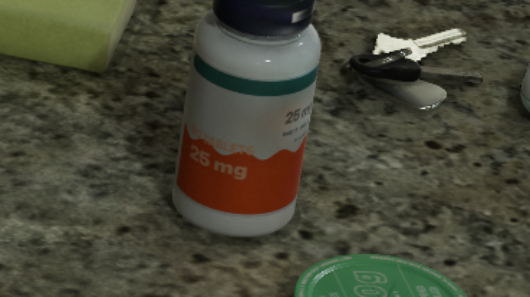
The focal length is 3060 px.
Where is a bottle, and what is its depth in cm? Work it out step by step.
Position in the image: (233, 69)
Edge pixels: (182, 117), (307, 135)
Size in the image = sqrt((307 - 182)^2 + (135 - 117)^2) = 126 px
True size: about 5.0 cm
Depth = focal length * true size / size in the image = 3060 * 5.0 / 126 = 121.4 cm
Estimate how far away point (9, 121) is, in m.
1.306
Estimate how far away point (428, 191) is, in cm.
128.6
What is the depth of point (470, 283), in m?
1.230
